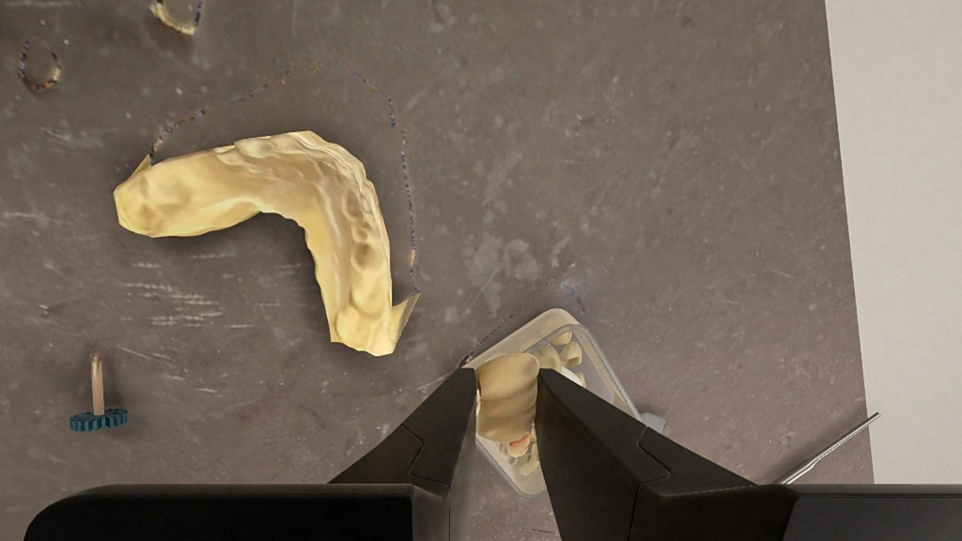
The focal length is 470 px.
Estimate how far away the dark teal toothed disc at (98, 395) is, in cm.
12.8
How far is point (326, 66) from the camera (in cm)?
11.9
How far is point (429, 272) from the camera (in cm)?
14.4
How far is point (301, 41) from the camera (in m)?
0.117
